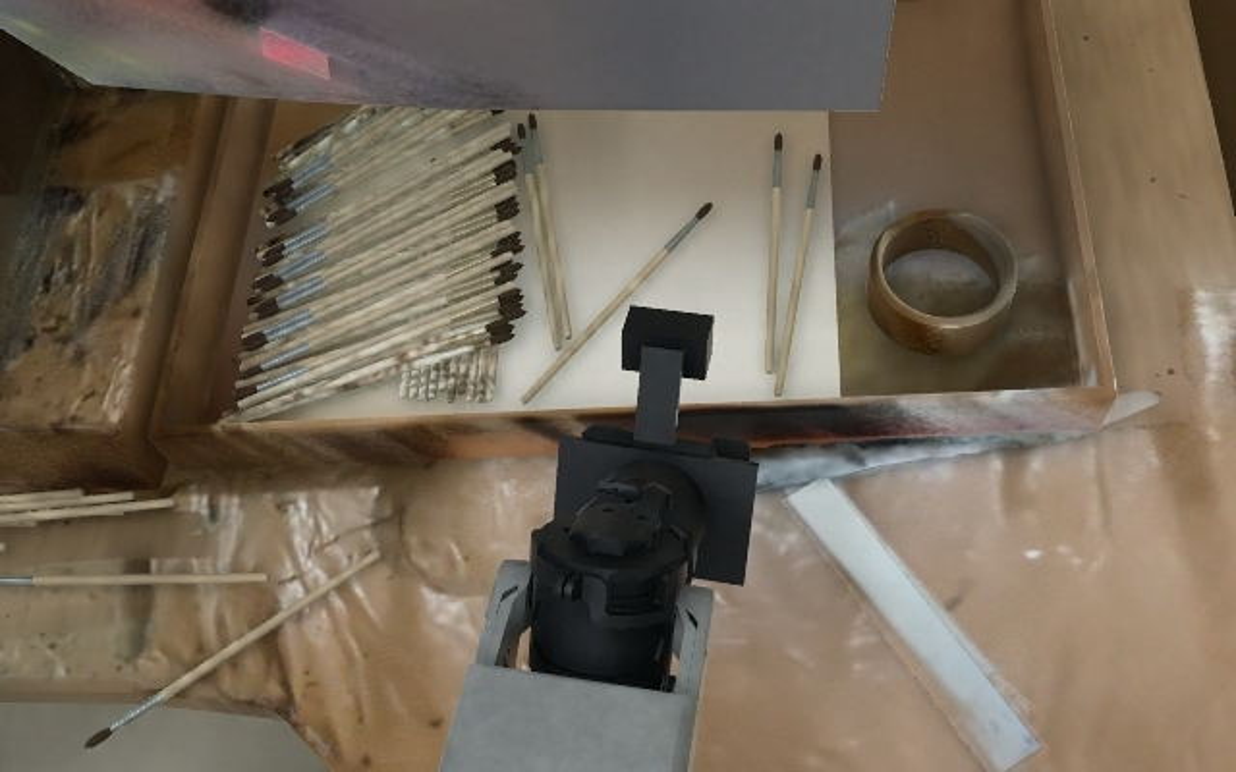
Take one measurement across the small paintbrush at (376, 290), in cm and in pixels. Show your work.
Actual size: about 20.4 cm
Edge pixels: (243, 350), (515, 228)
Apparent size = sqrt((515 - 243)^2 + (350 - 228)^2) = 298 px
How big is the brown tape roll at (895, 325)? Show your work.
Actual size: about 10.1 cm
Edge pixels: (926, 354), (955, 210)
Apparent size = sqrt((955 - 926)^2 + (354 - 210)^2) = 147 px
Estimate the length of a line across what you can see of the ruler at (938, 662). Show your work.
Actual size: about 20.3 cm
Edge pixels: (803, 488), (1017, 763)
Apparent size = sqrt((1017 - 803)^2 + (763 - 488)^2) = 348 px
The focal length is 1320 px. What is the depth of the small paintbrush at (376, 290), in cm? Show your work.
Depth = focal length * actual size / apparent size = 1320 * 20.4 / 298 = 90.4 cm
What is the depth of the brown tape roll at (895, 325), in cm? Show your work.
Depth = focal length * actual size / apparent size = 1320 * 10.1 / 147 = 90.7 cm
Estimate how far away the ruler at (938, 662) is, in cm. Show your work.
Depth = focal length * actual size / apparent size = 1320 * 20.3 / 348 = 77.0 cm
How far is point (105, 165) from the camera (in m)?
0.905
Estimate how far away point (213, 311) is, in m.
0.917
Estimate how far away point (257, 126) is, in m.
1.006
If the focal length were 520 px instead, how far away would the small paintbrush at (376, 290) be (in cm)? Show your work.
Depth = focal length * actual size / apparent size = 520 * 20.4 / 298 = 35.6 cm
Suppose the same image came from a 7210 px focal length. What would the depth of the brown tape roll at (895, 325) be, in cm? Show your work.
Depth = focal length * actual size / apparent size = 7210 * 10.1 / 147 = 495.4 cm
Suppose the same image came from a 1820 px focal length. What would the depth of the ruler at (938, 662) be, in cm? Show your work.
Depth = focal length * actual size / apparent size = 1820 * 20.3 / 348 = 106.2 cm
